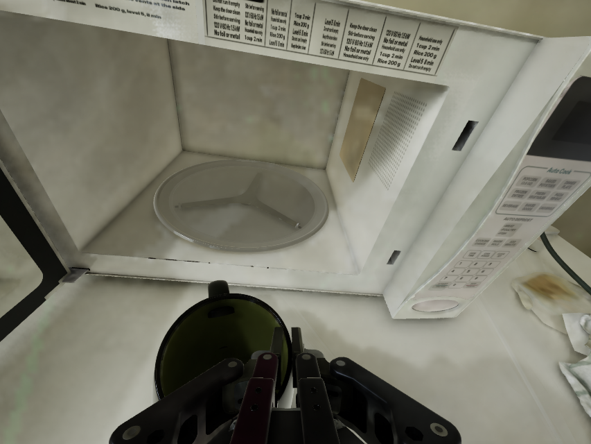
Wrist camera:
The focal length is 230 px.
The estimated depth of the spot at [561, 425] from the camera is 0.254 m.
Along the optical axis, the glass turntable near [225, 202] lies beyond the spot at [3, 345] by 0.167 m.
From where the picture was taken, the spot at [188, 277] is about 0.301 m away.
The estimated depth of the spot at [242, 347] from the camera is 0.240 m.
